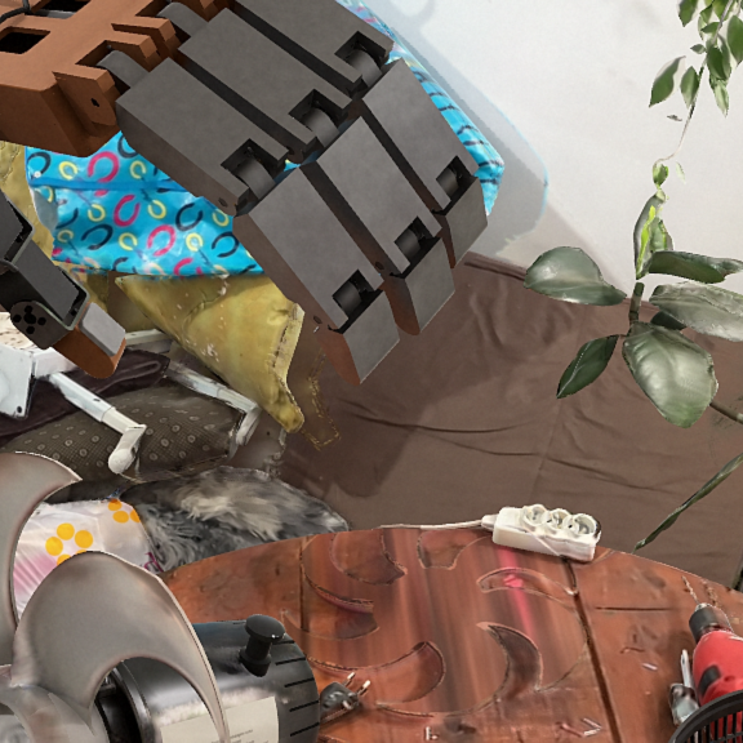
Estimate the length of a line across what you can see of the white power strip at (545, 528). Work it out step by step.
True size ≈ 12.2 cm
Endpoints: (483, 517), (598, 539)
Size in pixels = √((598 − 483)² + (539 − 517)²) = 117 px
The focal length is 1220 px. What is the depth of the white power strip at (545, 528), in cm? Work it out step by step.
Distance = focal length × true size ÷ size in pixels = 1220 × 12.2 ÷ 117 = 127.2 cm
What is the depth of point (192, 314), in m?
1.709
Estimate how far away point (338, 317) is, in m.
0.513
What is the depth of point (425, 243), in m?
0.549
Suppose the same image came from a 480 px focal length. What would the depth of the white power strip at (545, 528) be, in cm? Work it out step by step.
Distance = focal length × true size ÷ size in pixels = 480 × 12.2 ÷ 117 = 50.1 cm
